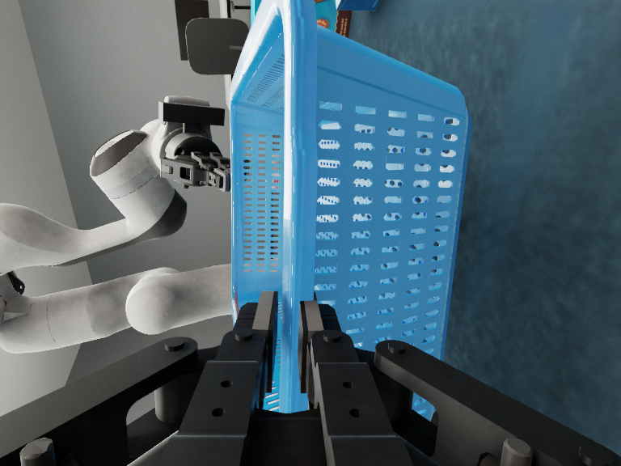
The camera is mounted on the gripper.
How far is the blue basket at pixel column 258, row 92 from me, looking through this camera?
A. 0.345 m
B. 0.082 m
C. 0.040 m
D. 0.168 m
A
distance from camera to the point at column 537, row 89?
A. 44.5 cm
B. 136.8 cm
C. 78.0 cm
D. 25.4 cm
D
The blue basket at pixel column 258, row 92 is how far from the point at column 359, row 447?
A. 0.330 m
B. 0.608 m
A
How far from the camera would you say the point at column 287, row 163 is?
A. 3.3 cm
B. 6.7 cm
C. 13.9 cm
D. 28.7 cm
C
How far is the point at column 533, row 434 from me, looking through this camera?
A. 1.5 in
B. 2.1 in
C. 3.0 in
C
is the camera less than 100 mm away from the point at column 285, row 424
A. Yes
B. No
A
